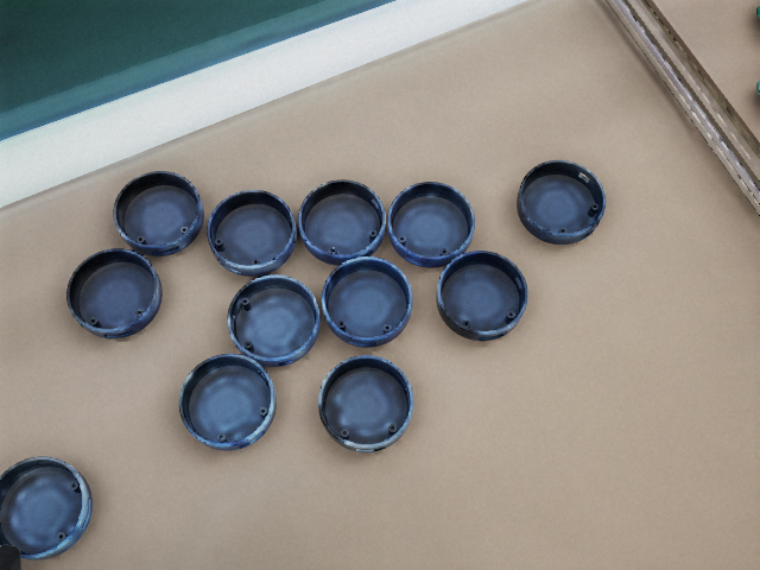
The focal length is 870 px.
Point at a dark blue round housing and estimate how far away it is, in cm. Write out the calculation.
Position in the image: (153, 211)
Opposite edges: (118, 233), (198, 194)
Span in the image = √((198 - 118)² + (233 - 194)²) = 89 px
Actual span ≈ 3.0 cm
Distance = focal length · actual span / span in the image = 870 · 3.0 / 89 = 29.3 cm
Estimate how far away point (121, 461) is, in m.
0.274
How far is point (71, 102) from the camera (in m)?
0.338
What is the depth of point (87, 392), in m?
0.282
